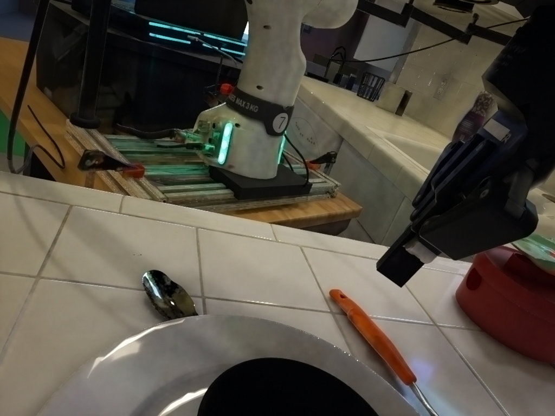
How far does the camera sit from point (243, 239)? (Unit: cm) -> Roughly 41.0 centimetres.
In this photo, does the beige canister at (389, 95) lie less than 240 centimetres from the point the shot was taken from? (yes/no) -> Yes.
Depth of the fish slice at (387, 348) from the viewer? (Unit: cm) -> Roughly 30.4 centimetres.
I'm trying to tell which is farther from the camera, the metal spoon at (168, 297) or the black wire basket at (360, 96). -> The black wire basket.
From where the camera sits, does point (322, 161) lie nearer than point (446, 65)? (yes/no) -> Yes.
In terms of distance to the camera, which is greater: point (78, 41) or point (228, 396)? -> Point (78, 41).
If you measured straight from the beige canister at (389, 95) to the black wire basket at (360, 96) with a ruler, what would you get? (Unit: cm) -> Roughly 22.1 centimetres.
Estimate the real-world distance between the metal spoon at (168, 297) and point (423, 390). (Unit: cm) -> Roughly 19.6 centimetres.
